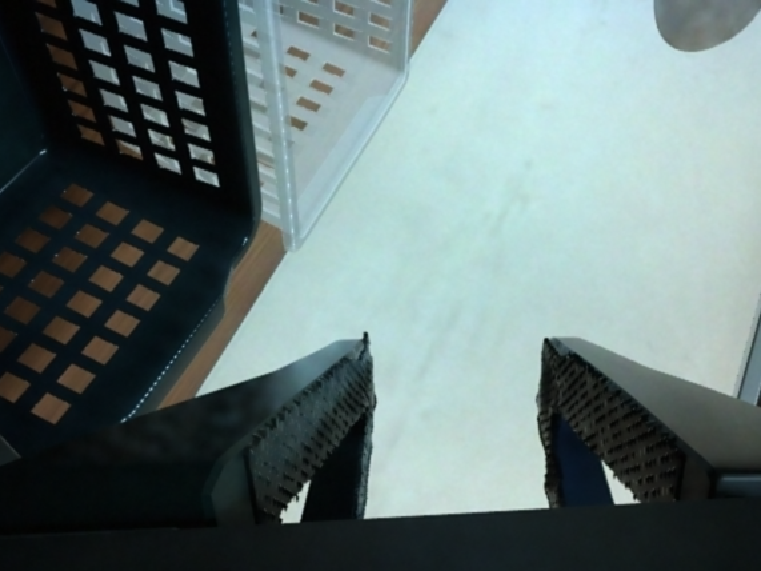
Q: how far left or right do the fingers have to go to be in line with the point at [211, 251]
Measure in inches. Reply in plain English.
A: The left-right offset of the point at [211, 251] with respect to the end effector is 4 inches to the left.
Q: Gripper tips nearest to the dark plastic container @ [1, 100] or the point at [92, 299]? Reply in plain English.
A: Measured against the dark plastic container @ [1, 100] and the point at [92, 299], the gripper tips sit closer to the dark plastic container @ [1, 100].
Q: Tell me the sideways offset of the point at [251, 178] relative to the end effector. Measure in inches. Reply in plain English.
A: The sideways correction needed to align the end effector with the point at [251, 178] is 3 inches to the left.
Q: Tell me how much farther the gripper must advance to line up with the point at [211, 251]. Measure in inches. Reply in plain English.
A: The remaining forward travel before the fingers are even with the point at [211, 251] is 6 inches.
